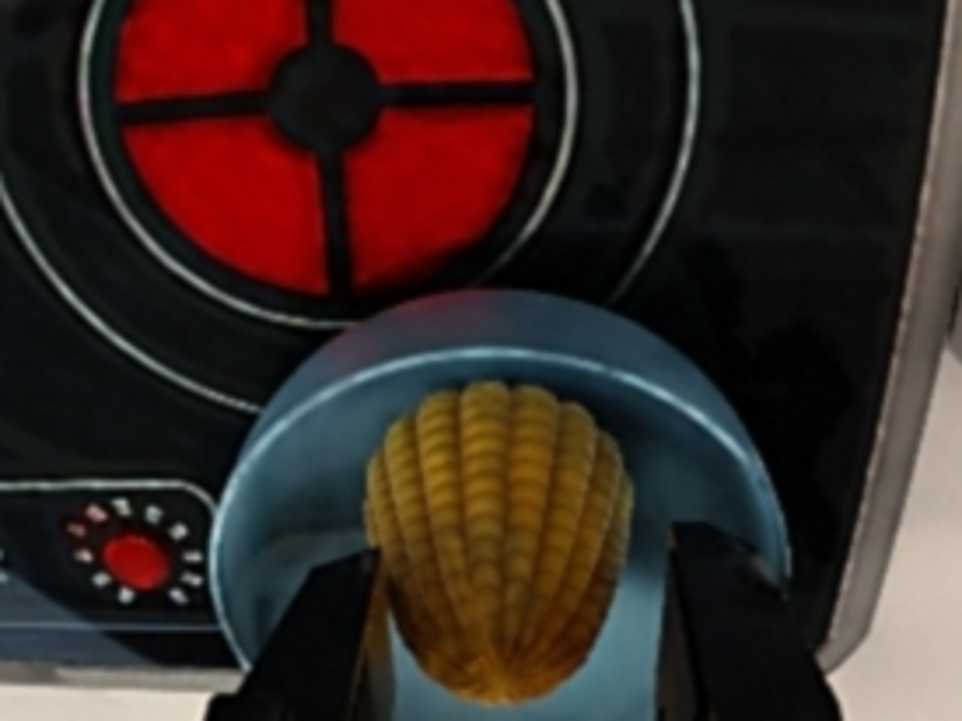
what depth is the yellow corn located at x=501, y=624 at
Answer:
Roughly 12.4 cm from the viewpoint.
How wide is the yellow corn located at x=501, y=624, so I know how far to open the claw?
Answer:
It measures about 3.6 cm.
